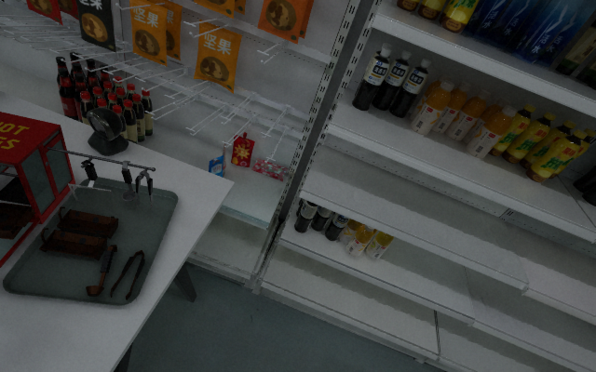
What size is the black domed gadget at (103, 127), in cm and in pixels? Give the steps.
Real size ≈ 14.4 cm
Edge pixels: (97, 108), (112, 155)
Size in pixels = √((112 - 97)² + (155 - 108)²) = 49 px
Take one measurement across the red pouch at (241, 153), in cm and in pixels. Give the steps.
Real size ≈ 16.5 cm
Edge pixels: (239, 165), (246, 133)
Size in pixels = √((246 - 239)² + (165 - 133)²) = 33 px
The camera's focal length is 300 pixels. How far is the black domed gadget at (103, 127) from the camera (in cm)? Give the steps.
Distance from the camera = focal length × real size / size in pixels = 300 × 14.4 / 49 = 88.2 cm
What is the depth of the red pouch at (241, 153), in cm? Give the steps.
Distance from the camera = focal length × real size / size in pixels = 300 × 16.5 / 33 = 150.0 cm
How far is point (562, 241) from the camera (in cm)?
134.6
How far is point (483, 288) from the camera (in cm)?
142.1
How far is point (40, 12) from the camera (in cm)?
111.3
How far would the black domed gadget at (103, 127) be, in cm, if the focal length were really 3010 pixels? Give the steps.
Distance from the camera = focal length × real size / size in pixels = 3010 × 14.4 / 49 = 884.6 cm
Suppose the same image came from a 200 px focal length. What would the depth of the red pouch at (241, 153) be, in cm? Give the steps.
Distance from the camera = focal length × real size / size in pixels = 200 × 16.5 / 33 = 100.0 cm
